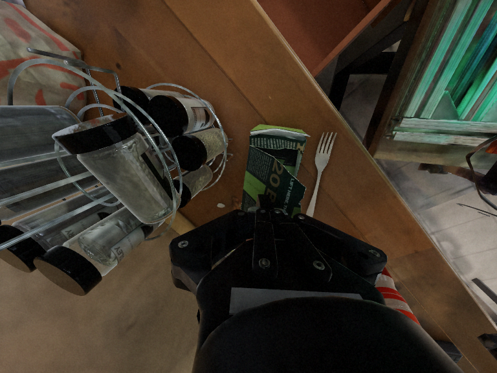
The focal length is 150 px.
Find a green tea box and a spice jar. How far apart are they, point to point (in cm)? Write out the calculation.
Green tea box: pixel (260, 169), depth ≈ 17.7 cm
Spice jar: pixel (143, 179), depth ≈ 11.9 cm
Difference in the image plane ≈ 9.7 cm
Depth difference = 17.7 − 11.9 = 5.8 cm
Straight-line distance = √(difference in the image plane² + depth difference²) = √(9.7² + 5.8²) = 11.3 cm
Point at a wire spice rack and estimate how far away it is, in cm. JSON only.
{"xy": [15, 72], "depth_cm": 11.5}
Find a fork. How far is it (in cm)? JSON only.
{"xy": [319, 161], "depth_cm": 25.4}
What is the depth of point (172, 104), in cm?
16.4
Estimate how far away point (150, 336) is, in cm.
24.4
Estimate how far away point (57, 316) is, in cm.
19.8
